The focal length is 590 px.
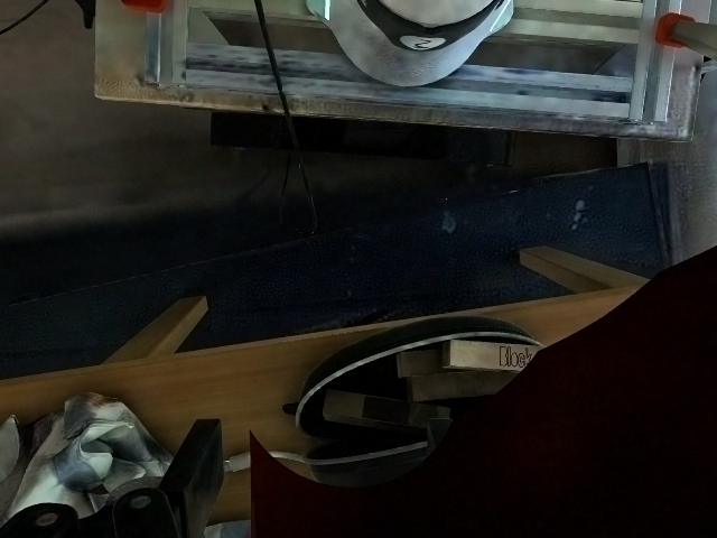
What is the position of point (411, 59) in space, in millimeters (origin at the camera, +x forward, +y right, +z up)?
(486, 44, 173)

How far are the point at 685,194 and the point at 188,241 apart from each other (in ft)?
3.19

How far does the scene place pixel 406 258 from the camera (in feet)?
3.02

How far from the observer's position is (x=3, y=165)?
1.26 metres

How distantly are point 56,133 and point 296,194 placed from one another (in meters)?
0.52

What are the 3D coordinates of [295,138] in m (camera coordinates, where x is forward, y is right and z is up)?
(0.637, -0.069, 0.141)

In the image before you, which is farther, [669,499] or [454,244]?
[454,244]

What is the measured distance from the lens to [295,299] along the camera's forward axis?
0.92 m

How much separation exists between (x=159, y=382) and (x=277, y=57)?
31.8 cm

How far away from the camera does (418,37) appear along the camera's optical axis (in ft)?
1.38

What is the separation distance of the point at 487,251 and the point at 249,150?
0.61 m

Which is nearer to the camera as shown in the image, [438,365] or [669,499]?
[669,499]

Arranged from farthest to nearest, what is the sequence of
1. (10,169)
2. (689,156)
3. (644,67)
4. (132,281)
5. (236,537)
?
(10,169), (689,156), (132,281), (644,67), (236,537)

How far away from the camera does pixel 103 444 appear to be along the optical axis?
35.8cm

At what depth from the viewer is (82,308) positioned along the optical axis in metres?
0.91

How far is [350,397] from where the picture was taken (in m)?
0.35

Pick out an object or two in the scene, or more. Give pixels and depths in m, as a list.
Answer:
- block (476, 360): 0.327 m

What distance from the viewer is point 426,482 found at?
0.055 feet
